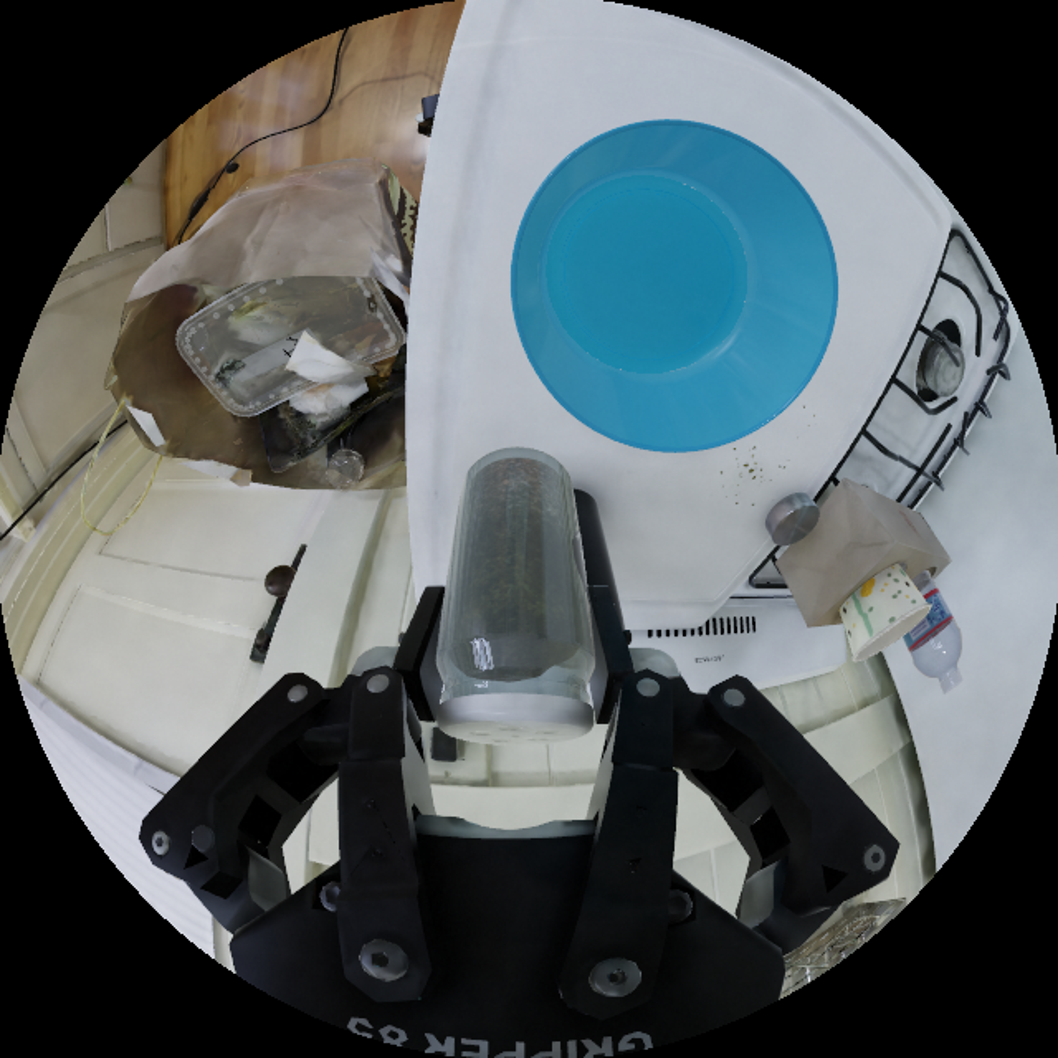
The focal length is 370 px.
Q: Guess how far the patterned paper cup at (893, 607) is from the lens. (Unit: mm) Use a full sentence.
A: Relative to the camera, the patterned paper cup at (893, 607) sits at a depth of 178 mm.
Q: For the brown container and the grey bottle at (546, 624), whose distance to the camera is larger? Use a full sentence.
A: As for the brown container and the grey bottle at (546, 624), the farther away is the brown container.
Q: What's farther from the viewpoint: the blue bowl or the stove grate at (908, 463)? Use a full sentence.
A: Of the two, the blue bowl and the stove grate at (908, 463), the farther is the stove grate.
